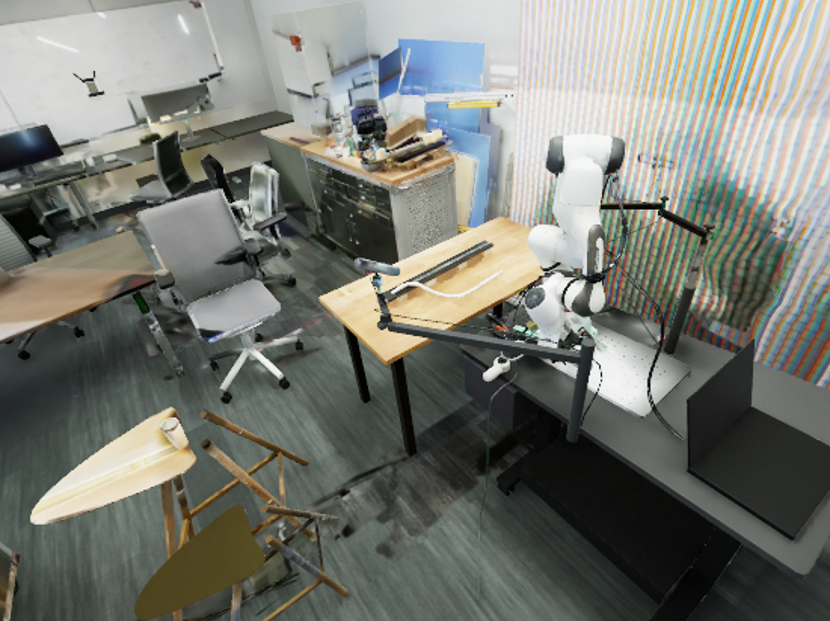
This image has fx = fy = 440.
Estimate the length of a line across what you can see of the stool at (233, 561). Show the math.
Physical span ≈ 41.3 cm
Edges: (206, 526), (275, 617)
Span in the image = sqrt((275 - 206)^2 + (617 - 526)^2) = 114 px
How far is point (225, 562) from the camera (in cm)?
140.4
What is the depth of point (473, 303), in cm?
193.7
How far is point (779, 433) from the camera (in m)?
1.235
